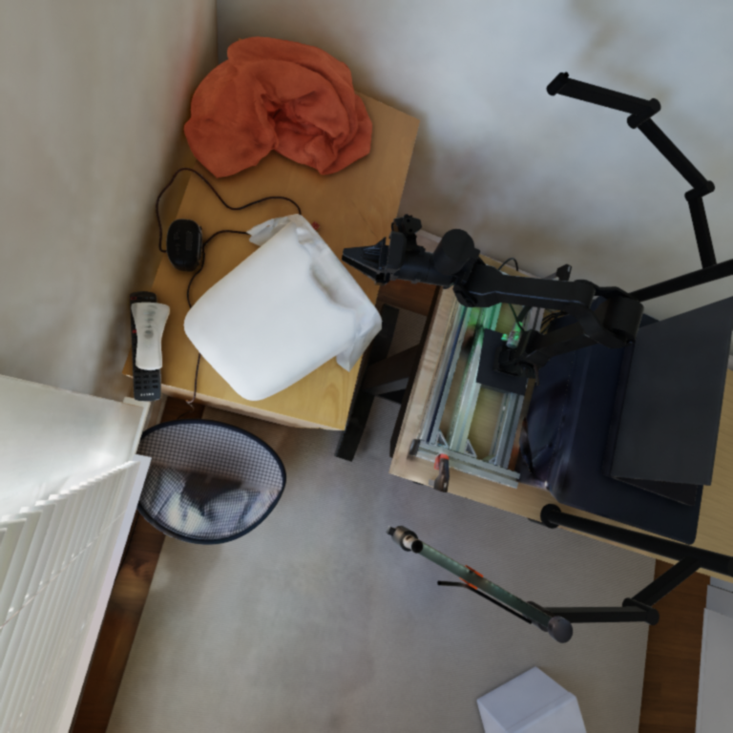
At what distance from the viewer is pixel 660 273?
5.485ft

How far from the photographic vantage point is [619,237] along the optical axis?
152.3cm

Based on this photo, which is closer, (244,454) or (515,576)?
(244,454)

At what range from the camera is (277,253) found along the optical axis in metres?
0.82

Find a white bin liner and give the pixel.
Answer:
(330, 282)

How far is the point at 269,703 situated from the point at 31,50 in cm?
186.7

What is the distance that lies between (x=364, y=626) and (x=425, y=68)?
70.89 inches

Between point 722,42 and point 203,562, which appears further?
point 203,562

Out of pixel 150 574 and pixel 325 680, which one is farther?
pixel 325 680

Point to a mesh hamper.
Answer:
(218, 471)

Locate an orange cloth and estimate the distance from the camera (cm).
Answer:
[306,115], 97.5 cm

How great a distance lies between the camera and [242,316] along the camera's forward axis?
80.6 cm

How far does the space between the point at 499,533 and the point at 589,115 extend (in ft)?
5.05

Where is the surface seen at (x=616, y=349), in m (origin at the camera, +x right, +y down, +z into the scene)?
(0.582, -0.039, 1.061)

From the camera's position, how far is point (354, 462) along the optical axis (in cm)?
177.1

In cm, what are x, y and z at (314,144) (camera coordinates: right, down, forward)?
(-11.6, -49.3, 101.0)

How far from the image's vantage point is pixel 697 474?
30.62 inches

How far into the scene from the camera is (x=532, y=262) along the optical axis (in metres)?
1.83

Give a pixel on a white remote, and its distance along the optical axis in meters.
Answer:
(148, 341), 0.860 meters

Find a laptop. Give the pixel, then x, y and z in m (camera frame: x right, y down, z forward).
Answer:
(679,359), at (0.621, -0.014, 0.903)

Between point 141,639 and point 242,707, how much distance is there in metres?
0.42

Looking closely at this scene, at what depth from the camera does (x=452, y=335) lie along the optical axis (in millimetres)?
1106
